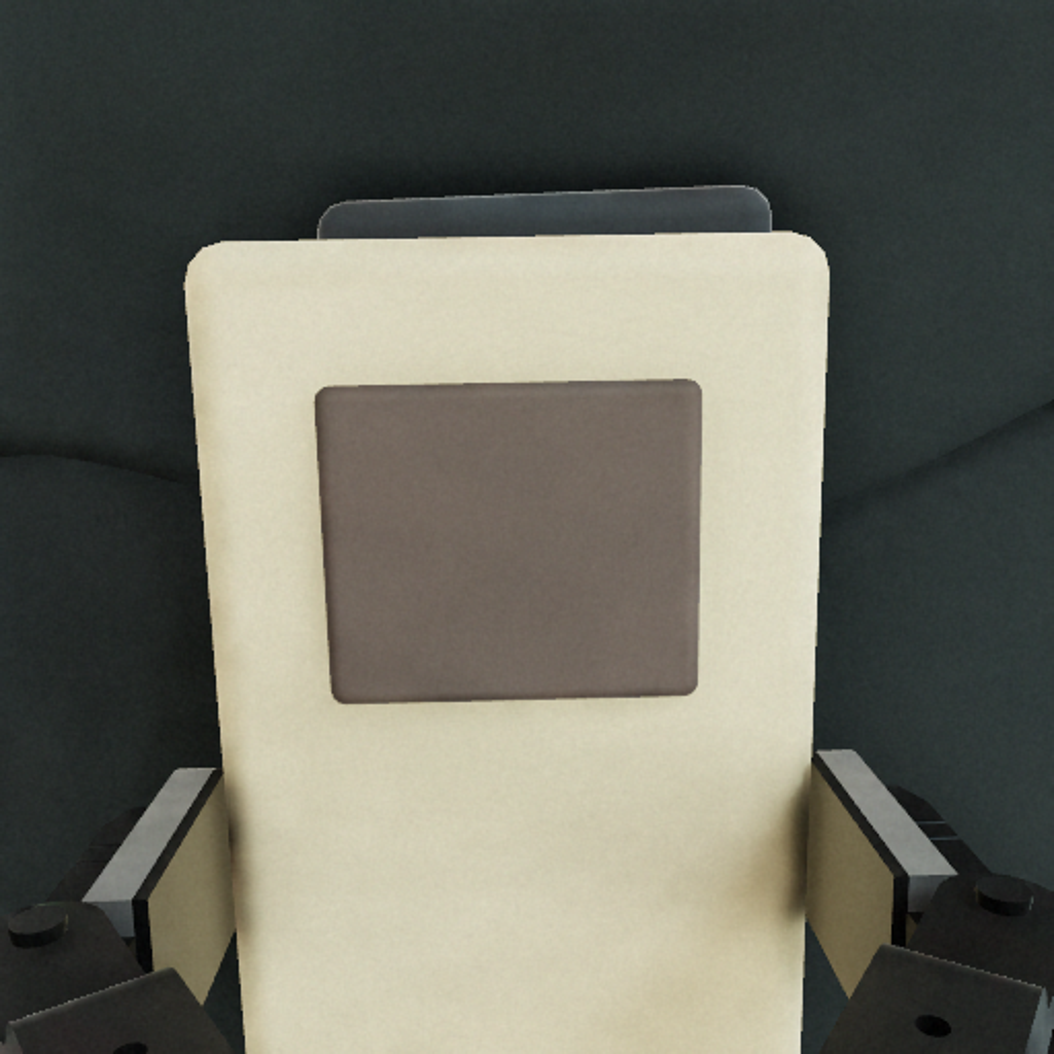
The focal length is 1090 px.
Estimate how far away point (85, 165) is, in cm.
17.7
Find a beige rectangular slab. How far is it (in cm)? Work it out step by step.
Pixel: (484, 554)
Endpoints: (214, 643), (814, 643)
Size in pixels = 814 - 214 = 600 px
Real size ≈ 7.4 cm
Distance from the camera = focal length × real size / size in pixels = 1090 × 7.4 / 600 = 13.4 cm
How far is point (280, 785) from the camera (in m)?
0.138
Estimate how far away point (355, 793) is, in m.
0.138
